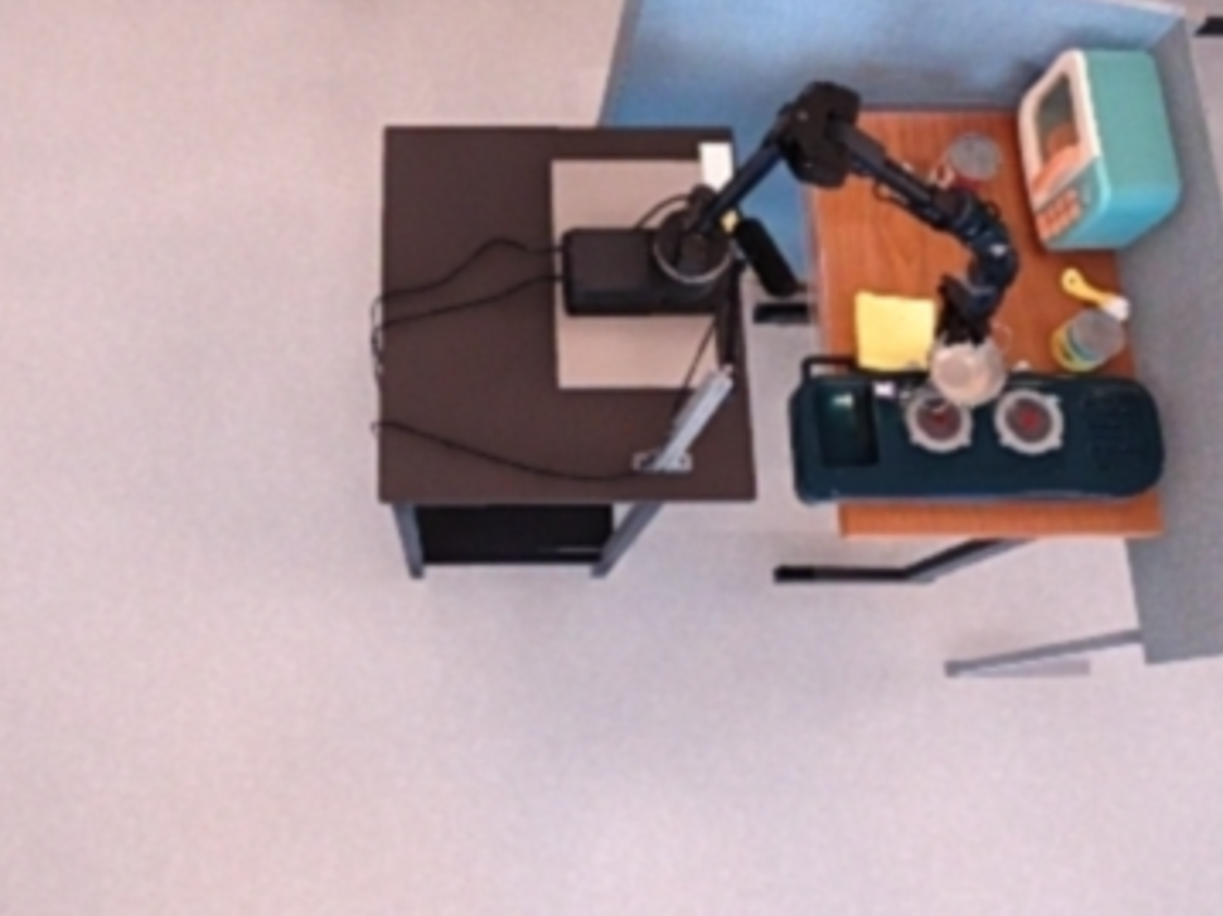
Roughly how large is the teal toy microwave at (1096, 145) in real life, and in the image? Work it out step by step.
Real span ≈ 25.2 cm
Opposite edges: (1081, 51), (1114, 248)
Apparent span = √((1114 - 1081)² + (248 - 51)²) = 200 px
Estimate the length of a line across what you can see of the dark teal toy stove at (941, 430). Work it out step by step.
Real span ≈ 46.2 cm
Opposite edges: (790, 430), (1161, 430)
Apparent span = 1161 - 790 = 371 px
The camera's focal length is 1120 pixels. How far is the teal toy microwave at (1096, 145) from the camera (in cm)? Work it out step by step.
Depth = focal length · real span / apparent span = 1120 · 25.2 / 200 = 141.1 cm
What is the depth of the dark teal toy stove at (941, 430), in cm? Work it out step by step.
Depth = focal length · real span / apparent span = 1120 · 46.2 / 371 = 139.5 cm
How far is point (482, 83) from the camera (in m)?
2.376
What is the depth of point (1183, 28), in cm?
137.5
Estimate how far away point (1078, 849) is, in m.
1.983
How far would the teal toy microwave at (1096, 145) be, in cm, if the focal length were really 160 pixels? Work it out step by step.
Depth = focal length · real span / apparent span = 160 · 25.2 / 200 = 20.2 cm
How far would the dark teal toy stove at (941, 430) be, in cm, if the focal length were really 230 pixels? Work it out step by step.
Depth = focal length · real span / apparent span = 230 · 46.2 / 371 = 28.6 cm
